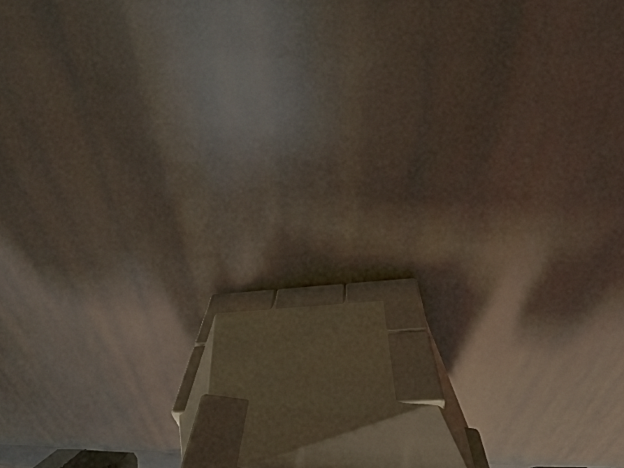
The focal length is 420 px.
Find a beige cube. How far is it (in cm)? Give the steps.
Position in the image: (288, 462)
Endpoints: (181, 465), (481, 440)
Apparent size = √((481 − 181)² + (465 − 440)²) = 301 px
Physical size ≈ 5.5 cm
Depth = focal length × physical size ÷ apparent size = 420 × 5.5 ÷ 301 = 7.7 cm
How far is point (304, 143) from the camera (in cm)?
8.6
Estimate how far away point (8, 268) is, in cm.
11.2
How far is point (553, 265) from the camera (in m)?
0.102
